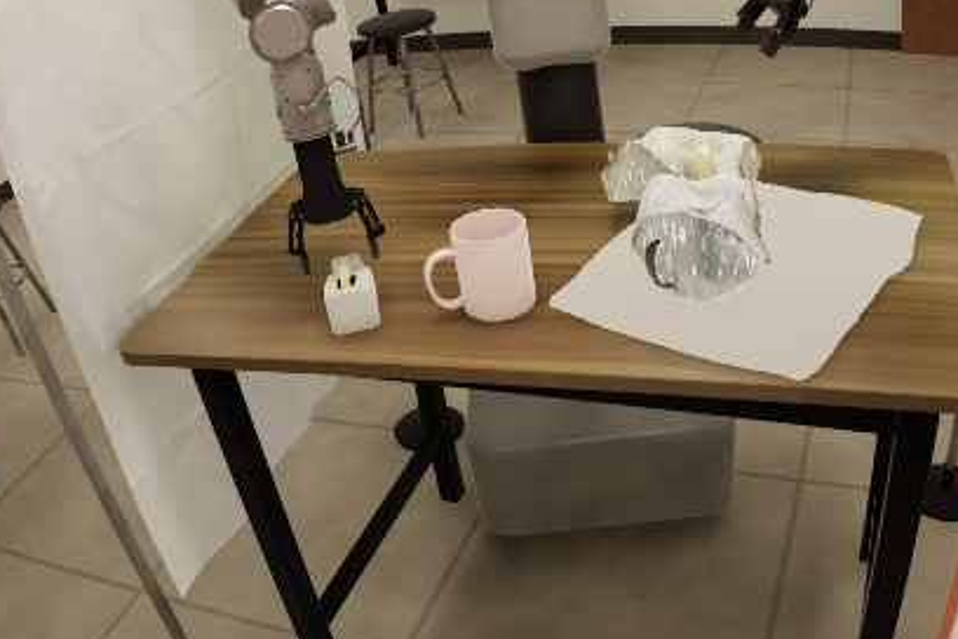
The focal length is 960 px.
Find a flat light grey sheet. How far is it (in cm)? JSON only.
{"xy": [761, 318], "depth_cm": 93.8}
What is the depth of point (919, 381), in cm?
81.2
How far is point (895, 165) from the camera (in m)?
1.174
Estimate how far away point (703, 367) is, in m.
0.892
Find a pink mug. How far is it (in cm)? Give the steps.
Location: (494, 257)
Endpoints: (470, 213), (485, 319)
Size in the image = √((485 - 470)² + (319 - 213)²) = 107 px
Physical size ≈ 11.8 cm
Distance from the camera = focal length · physical size / size in the image = 960 · 11.8 / 107 = 105.9 cm
